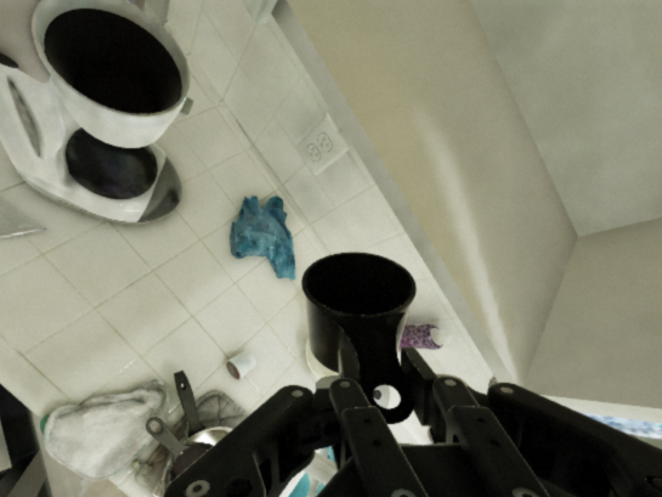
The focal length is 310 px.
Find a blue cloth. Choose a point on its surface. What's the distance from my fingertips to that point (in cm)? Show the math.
Where the fingertips would meet: at (376, 364), depth ≈ 16.7 cm
Blue cloth: at (255, 227), depth ≈ 66.8 cm
Forward = object depth - fingertip depth = 66.8 - 16.7 = 50.1 cm
Right of the fingertips ≈ -16.3 cm
Down from the fingertips ≈ -17.3 cm
Straight-line distance = √(forward² + right² + down²) = √(50.1² + (-16.3)² + (-17.3)²) = 55.5 cm
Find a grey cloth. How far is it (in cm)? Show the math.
Position in the image: (108, 444)
Edges: (100, 396), (121, 470)
Apparent span = √((121 - 100)² + (470 - 396)²) = 77 px
Actual span ≈ 12.4 cm
Depth = focal length · actual span / apparent span = 310 · 12.4 / 77 = 49.9 cm
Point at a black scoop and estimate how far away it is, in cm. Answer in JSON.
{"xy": [363, 291], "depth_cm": 26.1}
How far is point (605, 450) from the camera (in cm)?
8.6
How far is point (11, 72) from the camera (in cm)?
28.6
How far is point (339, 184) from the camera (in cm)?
64.8
